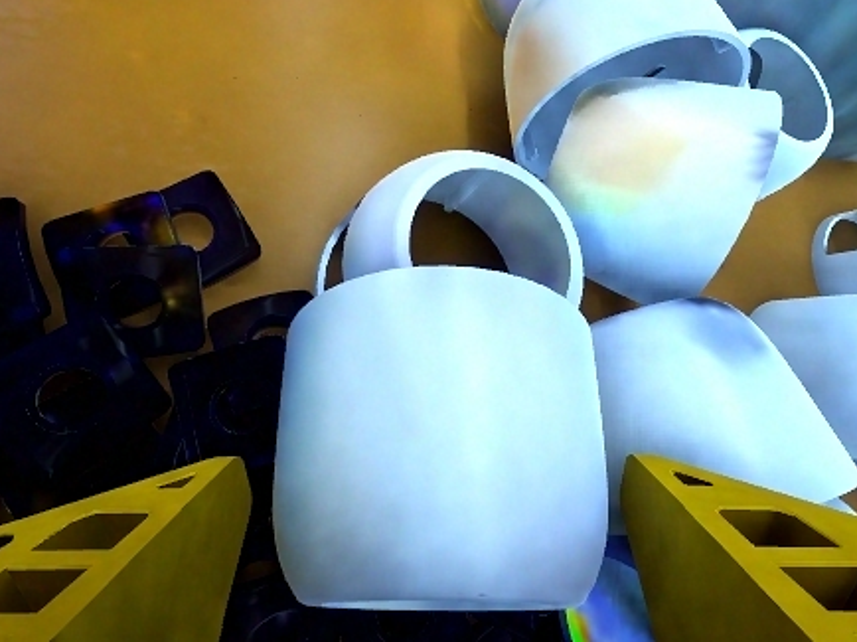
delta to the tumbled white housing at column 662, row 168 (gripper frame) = 0.053 meters right, then 0.053 meters up, then 0.041 meters forward
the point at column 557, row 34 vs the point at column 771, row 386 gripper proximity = the point at column 771, row 386
